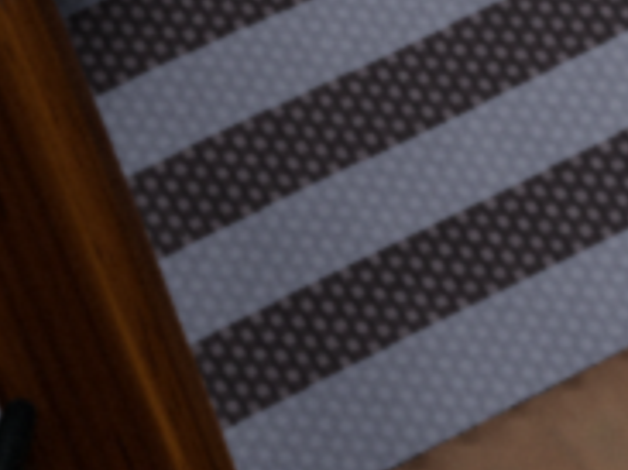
- distance camera point column 344, row 173
A) 67 cm
B) 221 cm
C) 121 cm
- A
- Tell me the distance between the camera and the utensil @ column 5, row 70.
A) 48 cm
B) 88 cm
- A
- Work out how far point column 255, row 337 is from the camera's viewpoint.
A) 30 cm
B) 66 cm
- B
- Which is closest to the camera between point column 180, row 413 and point column 276, row 409?
A) point column 276, row 409
B) point column 180, row 413
- B
- Checking: how far is point column 427, row 245 from my camera right now?
A) 94 cm
B) 66 cm
C) 134 cm
- B
